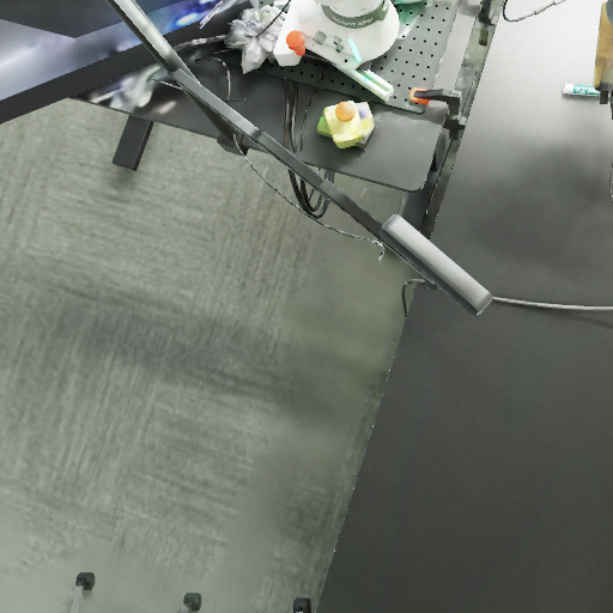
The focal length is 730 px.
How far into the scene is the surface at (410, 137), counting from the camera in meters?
Roughly 1.48 m
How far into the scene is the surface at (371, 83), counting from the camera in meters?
Roughly 1.46 m
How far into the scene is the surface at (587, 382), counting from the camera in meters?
Roughly 1.40 m
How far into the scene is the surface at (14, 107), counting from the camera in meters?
Roughly 1.62 m
